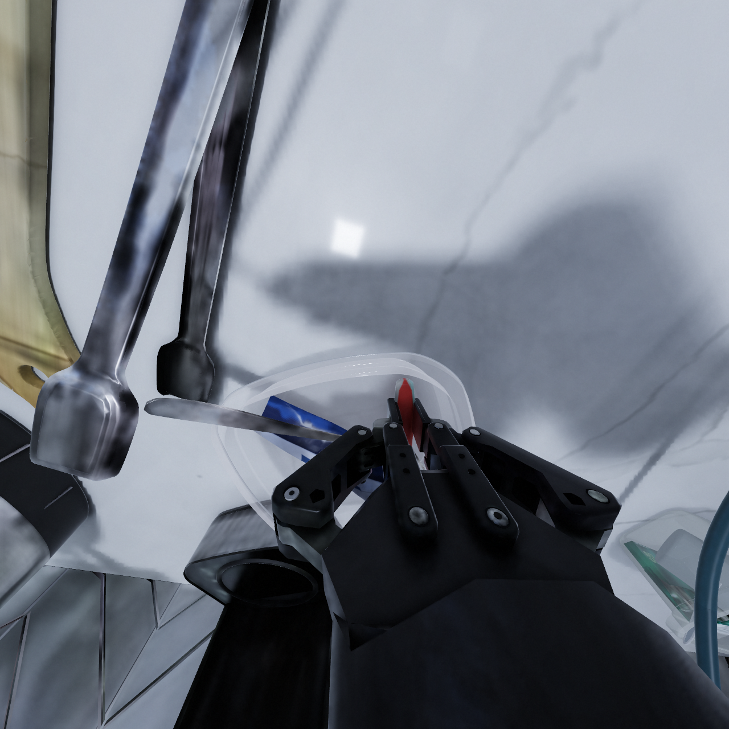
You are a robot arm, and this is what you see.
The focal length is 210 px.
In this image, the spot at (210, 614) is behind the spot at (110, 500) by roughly 6.4cm.
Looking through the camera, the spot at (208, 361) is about 15.5cm away.
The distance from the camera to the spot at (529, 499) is 10.0cm.
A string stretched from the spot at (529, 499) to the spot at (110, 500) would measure 38.3cm.
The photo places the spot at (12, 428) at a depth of 18.2cm.
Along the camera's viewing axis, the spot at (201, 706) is 18.5cm out.
